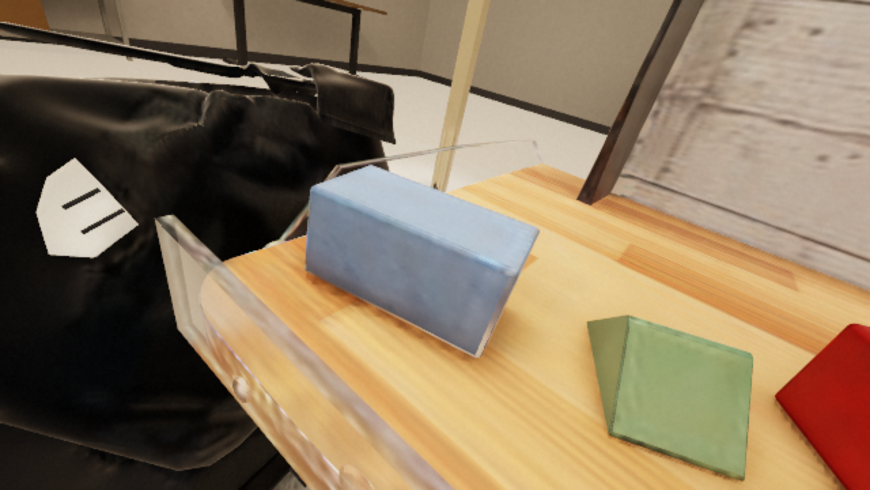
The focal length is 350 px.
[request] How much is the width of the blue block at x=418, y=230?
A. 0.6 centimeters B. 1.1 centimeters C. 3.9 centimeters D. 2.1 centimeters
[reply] C
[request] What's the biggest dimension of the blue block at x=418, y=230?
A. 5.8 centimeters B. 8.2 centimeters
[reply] A
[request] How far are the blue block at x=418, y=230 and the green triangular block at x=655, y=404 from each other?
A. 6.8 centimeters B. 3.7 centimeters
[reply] A
